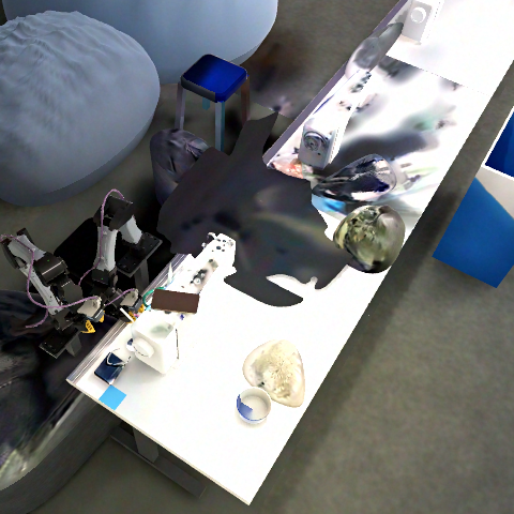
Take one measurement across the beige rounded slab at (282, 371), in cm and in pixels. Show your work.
Physical size ~ 22.3 cm
Opposite edges: (252, 351), (305, 387)
Size in pixels = sqrt((305 - 252)**2 + (387 - 351)**2) = 64 px
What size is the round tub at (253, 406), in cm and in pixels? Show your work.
Physical size ~ 12.7 cm
Opposite edges: (240, 417), (266, 392)
Size in pixels = sqrt((266 - 240)**2 + (417 - 392)**2) = 36 px
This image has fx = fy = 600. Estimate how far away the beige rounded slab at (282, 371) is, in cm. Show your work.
Distance = focal length * physical size / size in pixels = 600 * 22.3 / 64 = 209.1 cm
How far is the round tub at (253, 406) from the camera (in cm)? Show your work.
Distance = focal length * physical size / size in pixels = 600 * 12.7 / 36 = 211.7 cm
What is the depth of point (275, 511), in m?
2.577
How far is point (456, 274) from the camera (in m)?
3.348
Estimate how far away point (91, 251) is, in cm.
278.5
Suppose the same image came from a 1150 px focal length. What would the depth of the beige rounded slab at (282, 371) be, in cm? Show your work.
Distance = focal length * physical size / size in pixels = 1150 * 22.3 / 64 = 400.7 cm
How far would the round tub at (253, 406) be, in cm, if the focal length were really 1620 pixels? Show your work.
Distance = focal length * physical size / size in pixels = 1620 * 12.7 / 36 = 571.5 cm
